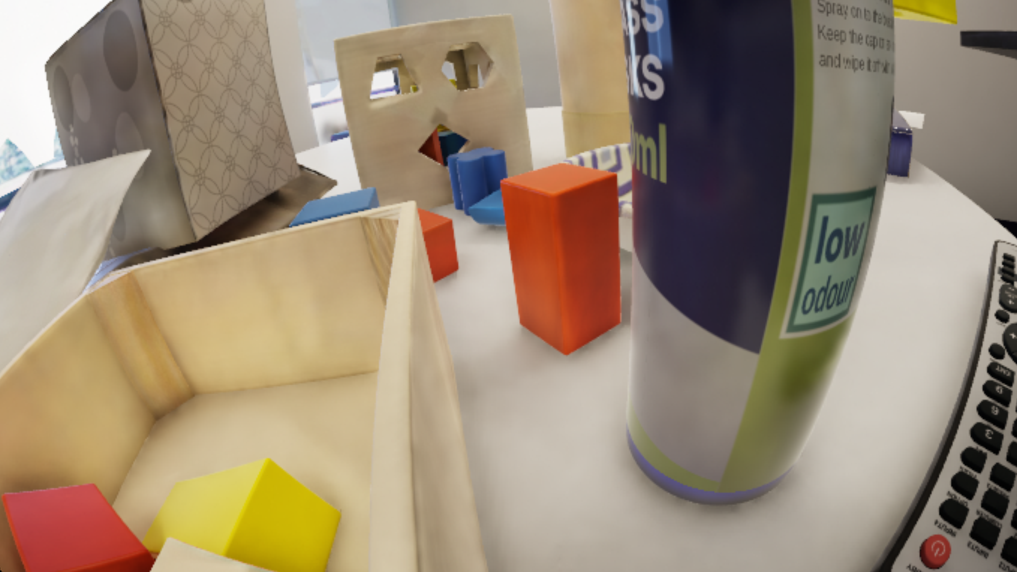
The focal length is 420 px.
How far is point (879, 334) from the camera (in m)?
0.115
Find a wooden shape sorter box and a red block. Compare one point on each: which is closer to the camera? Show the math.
Wooden shape sorter box: pixel (375, 131), depth ≈ 29.0 cm
Red block: pixel (563, 285), depth ≈ 13.4 cm
Compare the depths: 13.4 < 29.0
Closer to the camera: red block
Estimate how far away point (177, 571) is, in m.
0.041
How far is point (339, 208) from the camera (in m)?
0.139
